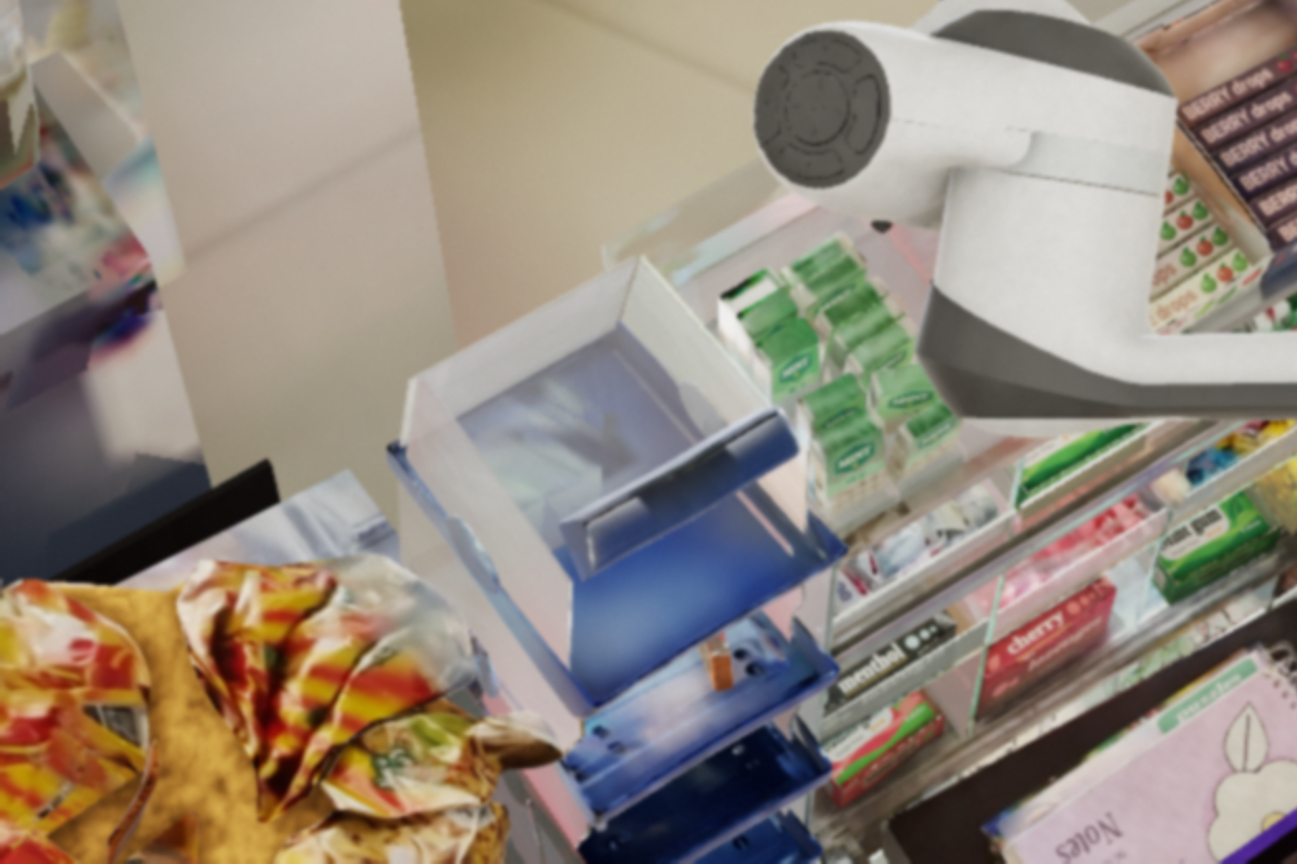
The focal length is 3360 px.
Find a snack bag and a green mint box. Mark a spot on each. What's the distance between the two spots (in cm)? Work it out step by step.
Snack bag: at (296, 704), depth: about 176.2 cm
Green mint box: at (908, 450), depth: about 169.3 cm
Offset in the image plane: about 34.6 cm
Depth offset = 176.2 - 169.3 = 6.9 cm
Straight-line distance = sqrt(offset in the image plane^2 + depth offset^2) = sqrt(34.6^2 + 6.9^2) = 35.3 cm
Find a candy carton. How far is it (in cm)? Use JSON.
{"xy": [1196, 36], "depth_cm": 188.5}
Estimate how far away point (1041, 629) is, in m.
2.16
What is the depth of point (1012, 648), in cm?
214.9
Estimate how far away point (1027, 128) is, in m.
1.45
